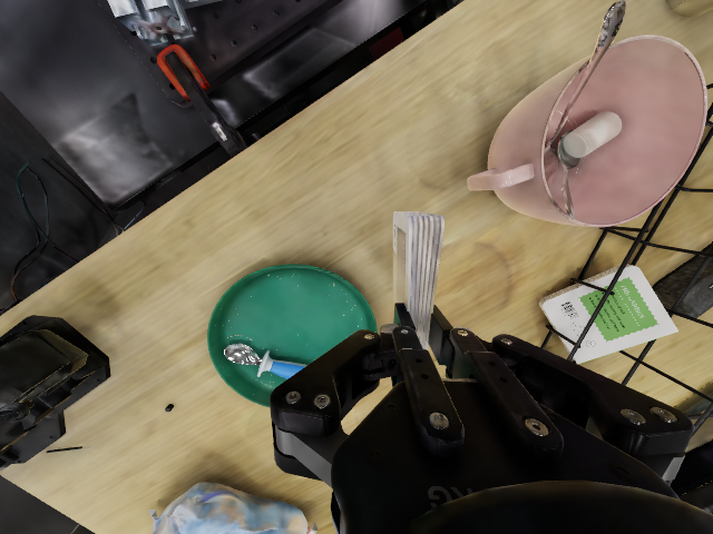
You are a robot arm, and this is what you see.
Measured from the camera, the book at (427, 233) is 13.9 centimeters away.
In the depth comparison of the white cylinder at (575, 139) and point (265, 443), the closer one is the white cylinder at (575, 139).
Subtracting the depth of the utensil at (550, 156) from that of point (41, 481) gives 8.5 centimeters.
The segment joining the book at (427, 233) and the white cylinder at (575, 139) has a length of 21.2 centimeters.
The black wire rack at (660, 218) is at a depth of 29.3 centimeters.
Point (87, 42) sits 24.3 centimeters from the camera.
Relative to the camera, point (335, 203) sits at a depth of 26.0 centimeters.
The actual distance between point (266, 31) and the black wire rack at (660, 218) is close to 48.6 centimeters.
